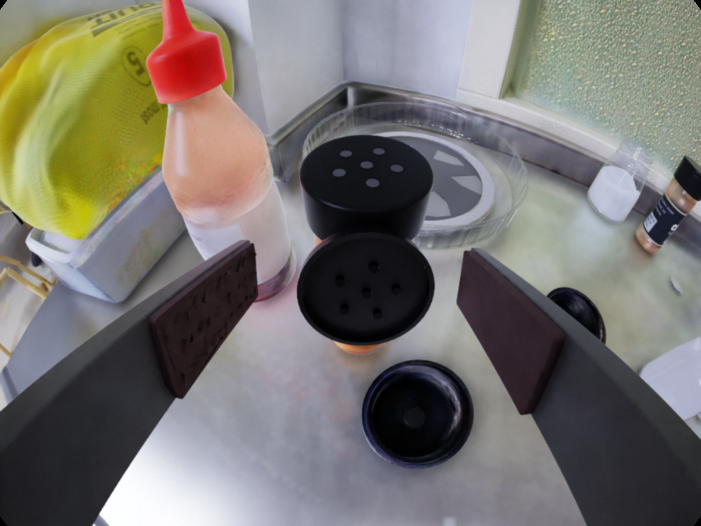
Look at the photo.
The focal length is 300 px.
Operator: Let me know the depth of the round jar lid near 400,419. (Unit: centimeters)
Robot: ~13.8 centimeters
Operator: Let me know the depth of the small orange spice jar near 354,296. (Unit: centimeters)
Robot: ~8.6 centimeters
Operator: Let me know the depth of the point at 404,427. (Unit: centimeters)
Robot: ~13.6 centimeters
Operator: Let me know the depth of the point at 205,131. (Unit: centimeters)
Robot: ~10.2 centimeters
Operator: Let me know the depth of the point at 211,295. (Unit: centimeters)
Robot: ~6.6 centimeters
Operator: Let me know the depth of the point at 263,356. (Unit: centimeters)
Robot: ~16.6 centimeters
